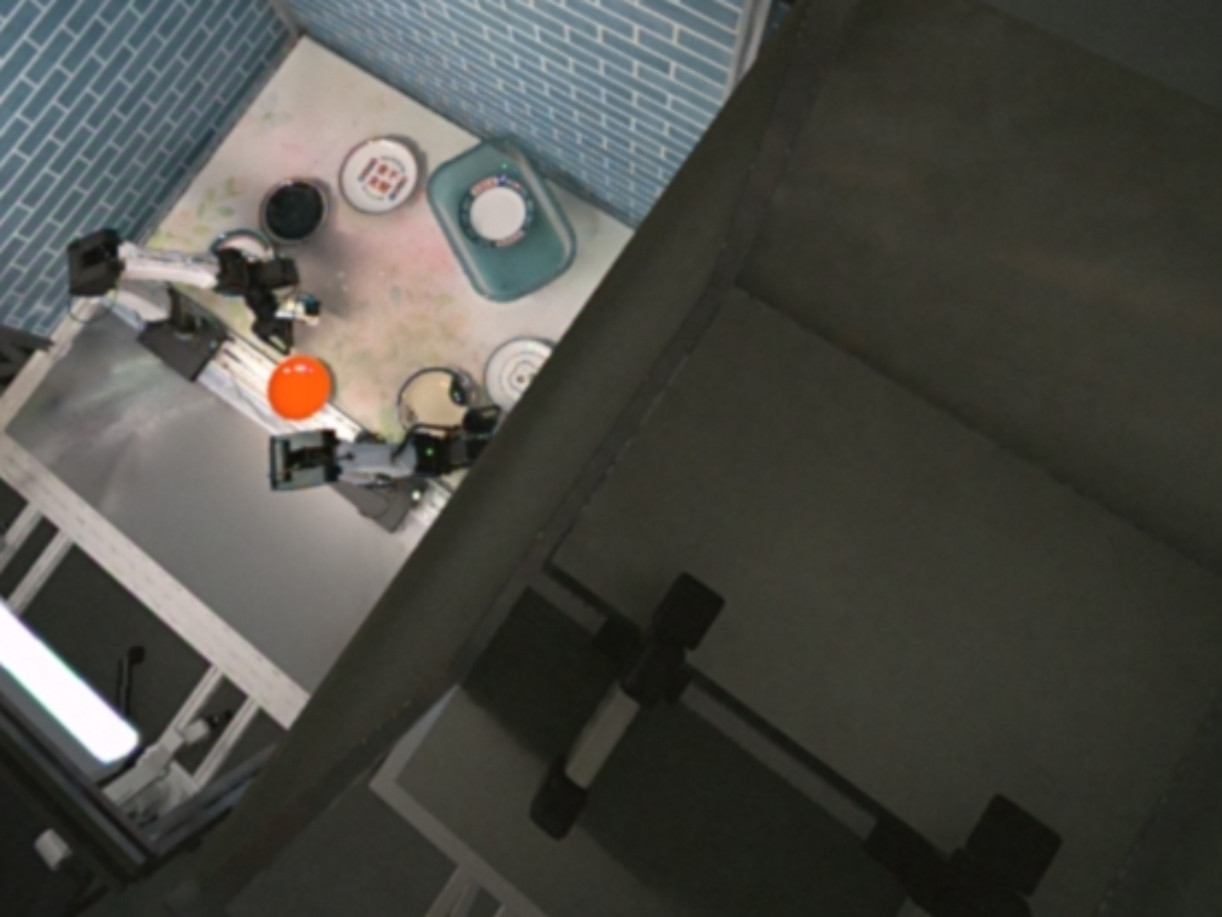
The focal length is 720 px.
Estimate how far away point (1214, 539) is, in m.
1.295
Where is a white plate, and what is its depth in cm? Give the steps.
Pixel: (506, 199)
Endpoints: (457, 212), (533, 212)
Size in pixels = 533 - 457 = 76 px
Physical size ~ 17.8 cm
Depth = focal length * physical size / size in pixels = 720 * 17.8 / 76 = 168.6 cm
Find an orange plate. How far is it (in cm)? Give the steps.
Pixel: (300, 401)
Endpoints: (297, 356), (297, 422)
Size in pixels = 422 - 356 = 66 px
Physical size ~ 15.3 cm
Depth = focal length * physical size / size in pixels = 720 * 15.3 / 66 = 166.9 cm
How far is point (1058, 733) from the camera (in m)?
1.331
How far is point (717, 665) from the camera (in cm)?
143.2
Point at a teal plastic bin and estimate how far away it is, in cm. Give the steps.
Pixel: (506, 275)
Endpoints: (451, 248), (551, 192)
Size in pixels = sqrt((551 - 451)**2 + (248 - 192)**2) = 115 px
Physical size ~ 25.3 cm
Depth = focal length * physical size / size in pixels = 720 * 25.3 / 115 = 158.4 cm
